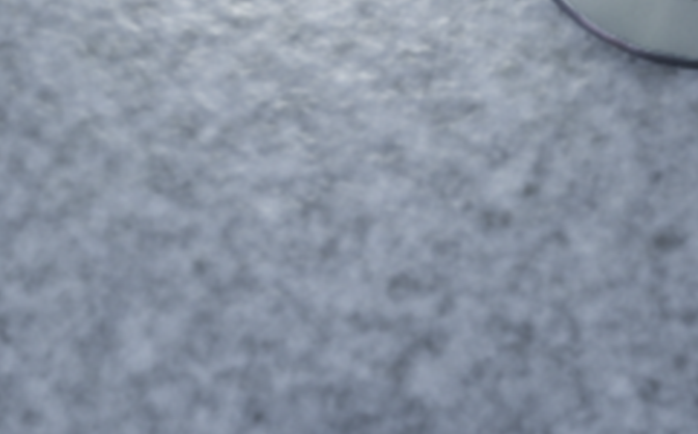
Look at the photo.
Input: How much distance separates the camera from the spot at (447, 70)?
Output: Around 18.4 cm
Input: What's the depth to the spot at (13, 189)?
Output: Around 18.3 cm
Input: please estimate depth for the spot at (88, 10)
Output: Around 19.0 cm
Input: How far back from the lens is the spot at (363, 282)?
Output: Around 17.7 cm
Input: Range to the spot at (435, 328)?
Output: Around 17.4 cm
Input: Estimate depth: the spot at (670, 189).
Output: Around 17.8 cm
